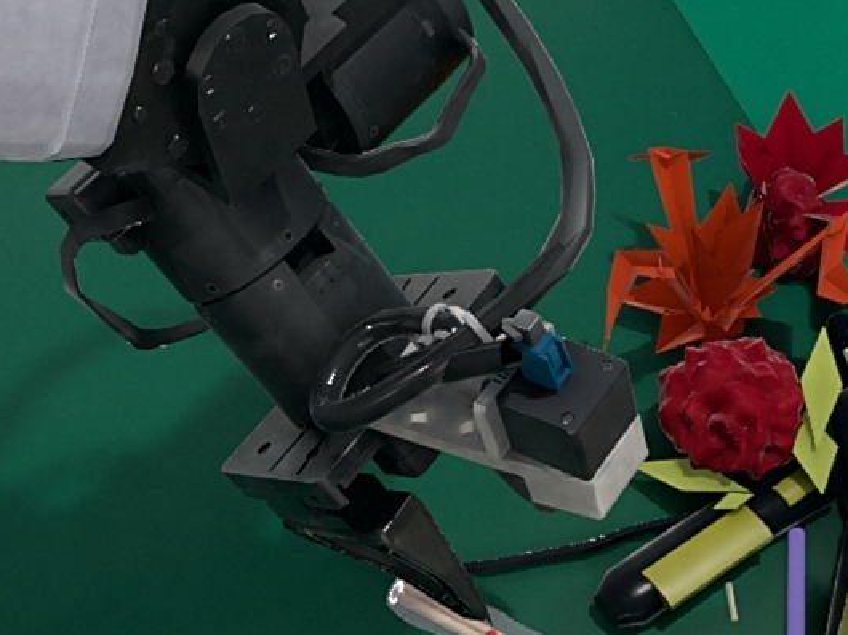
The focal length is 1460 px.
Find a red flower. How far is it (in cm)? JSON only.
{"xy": [727, 415], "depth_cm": 61.9}
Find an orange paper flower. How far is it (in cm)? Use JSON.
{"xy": [711, 264], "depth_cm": 66.0}
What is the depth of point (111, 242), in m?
0.444
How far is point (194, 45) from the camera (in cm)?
36.5
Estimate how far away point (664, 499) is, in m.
0.646
